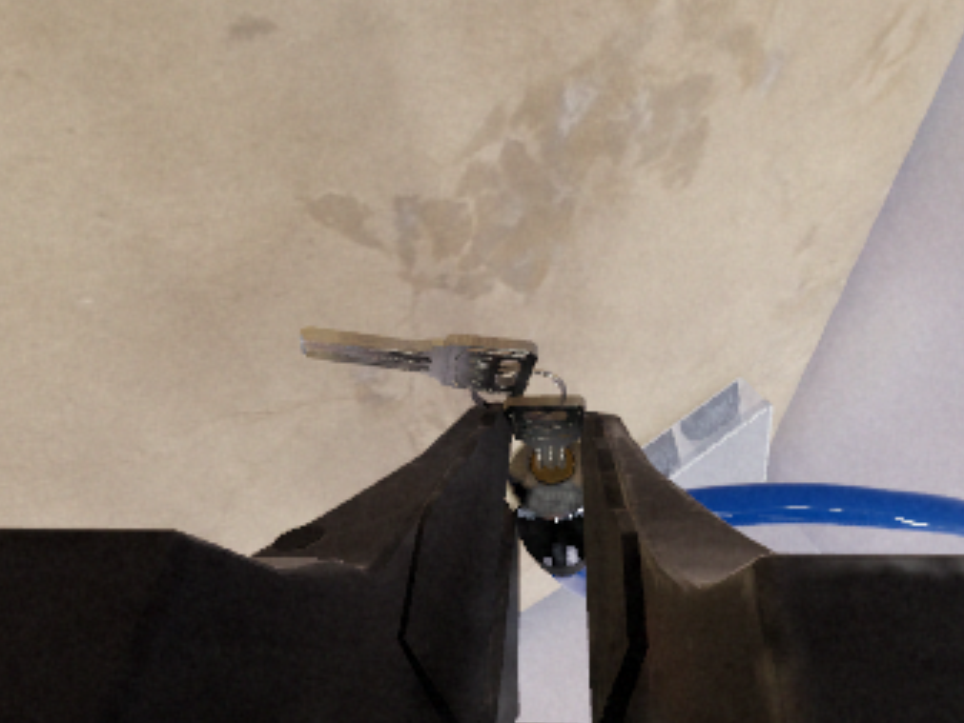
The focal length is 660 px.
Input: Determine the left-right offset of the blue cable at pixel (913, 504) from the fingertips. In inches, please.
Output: 4.2 right
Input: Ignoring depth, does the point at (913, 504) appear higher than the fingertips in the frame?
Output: no
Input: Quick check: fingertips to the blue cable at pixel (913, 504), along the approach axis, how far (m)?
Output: 0.005
